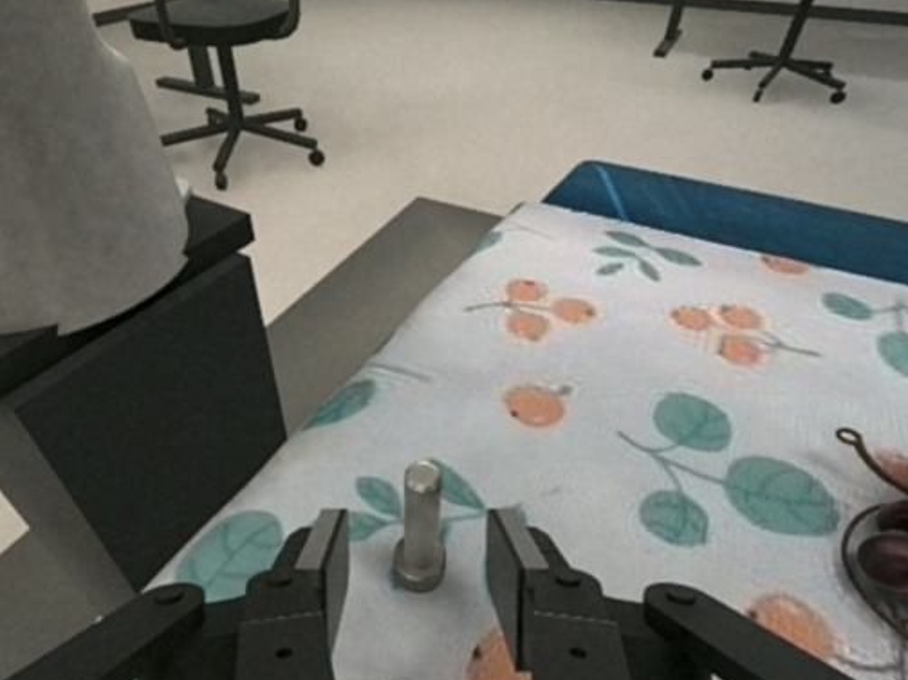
As shown by the wrist cam, the gripper reaches point 58,103 in aim by moving up.
Looking down the gripper's axis, the fingertips are behind point 58,103 by 86 mm.
Projected onto the approach axis, the distance from the fingertips to point 235,392 comes to 208 mm.
The end effector points straight at point 235,392 after shifting 109 mm left and 9 mm up.
The lateral offset of point 58,103 from the gripper fingertips is 137 mm left.
